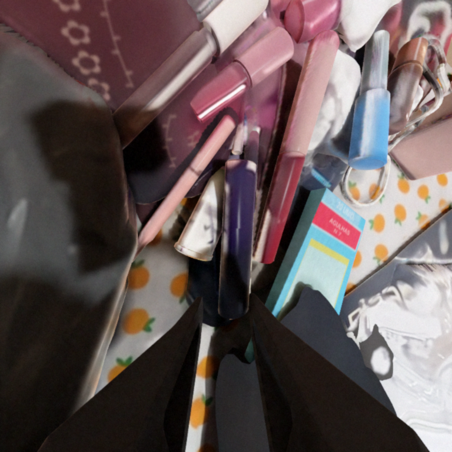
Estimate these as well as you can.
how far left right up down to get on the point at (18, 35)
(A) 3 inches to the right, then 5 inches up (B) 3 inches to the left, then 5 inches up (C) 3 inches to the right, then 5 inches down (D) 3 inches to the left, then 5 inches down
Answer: B
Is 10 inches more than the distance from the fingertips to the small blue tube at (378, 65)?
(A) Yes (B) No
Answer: A
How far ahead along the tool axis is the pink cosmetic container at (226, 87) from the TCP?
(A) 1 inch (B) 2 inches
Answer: A
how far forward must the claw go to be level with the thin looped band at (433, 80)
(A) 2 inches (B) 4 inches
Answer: A
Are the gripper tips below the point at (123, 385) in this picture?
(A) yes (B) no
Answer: B
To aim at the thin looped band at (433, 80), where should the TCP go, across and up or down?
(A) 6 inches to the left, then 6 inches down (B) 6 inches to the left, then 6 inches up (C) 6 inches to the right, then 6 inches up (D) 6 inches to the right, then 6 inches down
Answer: C
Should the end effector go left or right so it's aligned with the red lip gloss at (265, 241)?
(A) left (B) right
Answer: B
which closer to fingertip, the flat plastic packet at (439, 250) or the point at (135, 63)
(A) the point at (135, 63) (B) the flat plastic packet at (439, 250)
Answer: A
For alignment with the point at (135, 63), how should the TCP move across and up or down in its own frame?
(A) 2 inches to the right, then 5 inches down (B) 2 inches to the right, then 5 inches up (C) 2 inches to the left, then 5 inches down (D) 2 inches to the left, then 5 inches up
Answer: D
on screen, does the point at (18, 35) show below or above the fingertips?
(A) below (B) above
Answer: B
